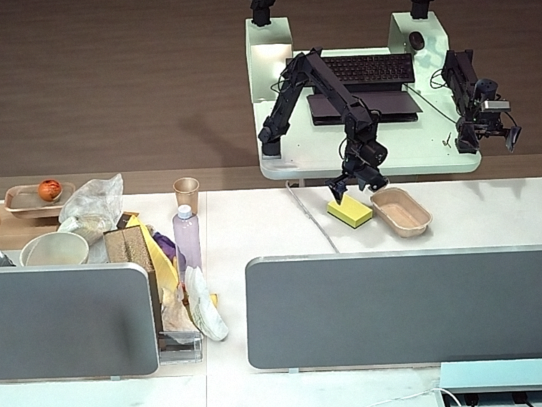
Would you say the large clear bag seen at column 99, row 203 is behind the clear container seen at column 178, row 351, depth-wise, from the camera's view? Write 1 for yes and 0 for no. 1
Compared to point column 392, row 266, how much farther from the lens is point column 238, row 302 (meters)? No need to be exact. ~0.4 m
how far away is point column 145, row 296 from the camera in this shot
Report lengths in meters. No need to be exact. ~1.6 m
